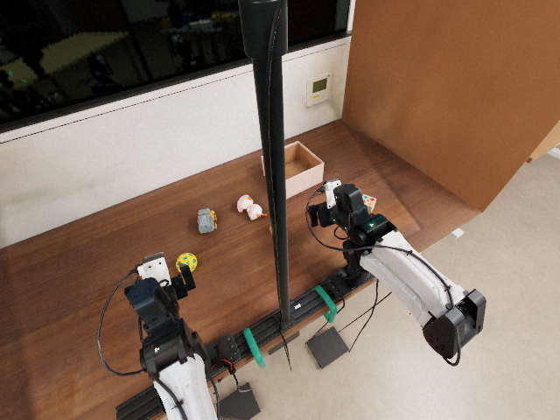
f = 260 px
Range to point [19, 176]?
33.1 in

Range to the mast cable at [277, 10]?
6.5 in

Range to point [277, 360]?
51.6 in

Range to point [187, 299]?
30.9 in

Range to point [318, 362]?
49.5 in

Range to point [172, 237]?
37.1 in

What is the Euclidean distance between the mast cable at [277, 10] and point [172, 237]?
35.5 in

